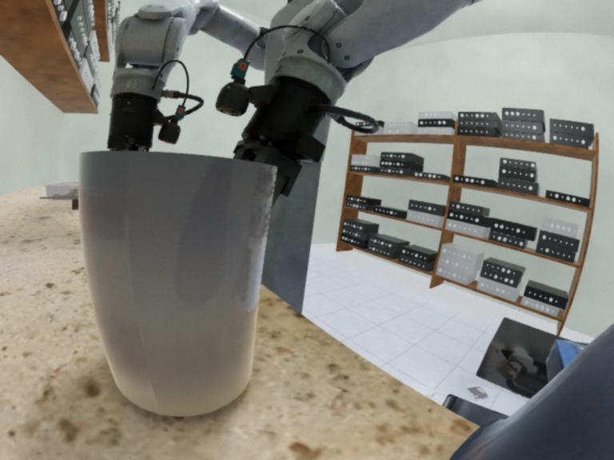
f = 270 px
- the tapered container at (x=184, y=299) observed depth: 0.067 m
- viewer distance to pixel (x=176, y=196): 0.060 m
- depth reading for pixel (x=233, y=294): 0.079 m
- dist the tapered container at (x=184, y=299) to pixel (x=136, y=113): 0.323 m
